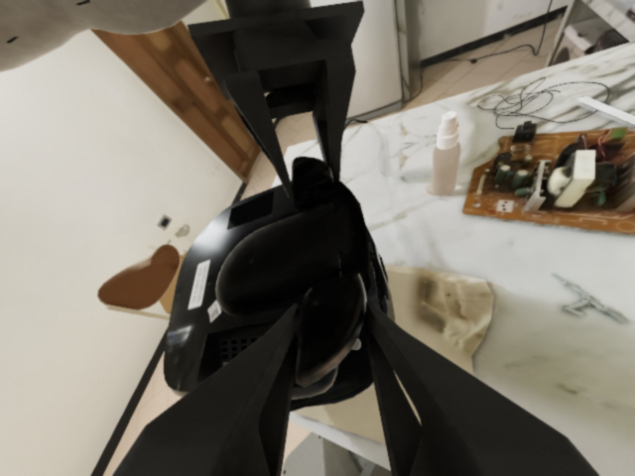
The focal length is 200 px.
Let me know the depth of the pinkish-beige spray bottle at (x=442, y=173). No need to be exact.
28 cm

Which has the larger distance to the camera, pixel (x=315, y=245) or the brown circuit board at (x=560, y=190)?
the brown circuit board at (x=560, y=190)

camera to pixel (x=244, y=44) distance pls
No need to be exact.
11 cm

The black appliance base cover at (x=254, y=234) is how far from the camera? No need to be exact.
16 cm

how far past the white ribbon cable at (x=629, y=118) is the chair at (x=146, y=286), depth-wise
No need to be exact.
89 cm

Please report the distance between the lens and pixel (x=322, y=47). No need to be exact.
12 cm

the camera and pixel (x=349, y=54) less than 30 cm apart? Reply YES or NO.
YES

